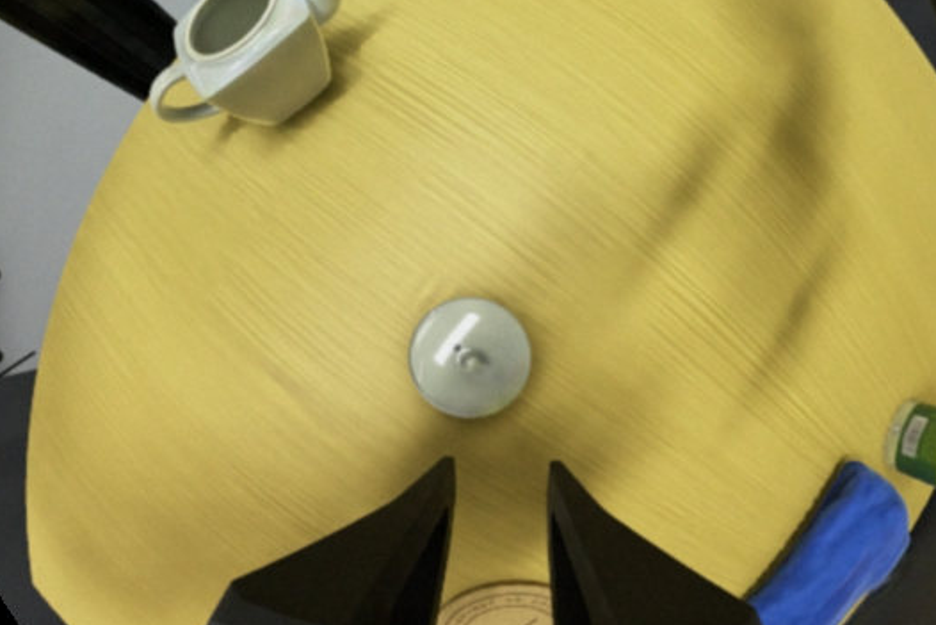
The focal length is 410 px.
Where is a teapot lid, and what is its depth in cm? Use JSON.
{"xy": [456, 364], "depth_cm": 18.0}
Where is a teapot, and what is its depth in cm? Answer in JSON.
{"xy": [225, 38], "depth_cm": 14.7}
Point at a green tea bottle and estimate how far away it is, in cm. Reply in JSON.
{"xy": [920, 428], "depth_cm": 18.3}
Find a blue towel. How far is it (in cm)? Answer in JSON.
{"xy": [847, 545], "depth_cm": 17.2}
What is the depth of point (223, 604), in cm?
3.2
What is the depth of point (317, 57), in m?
0.152
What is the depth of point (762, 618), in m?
0.183
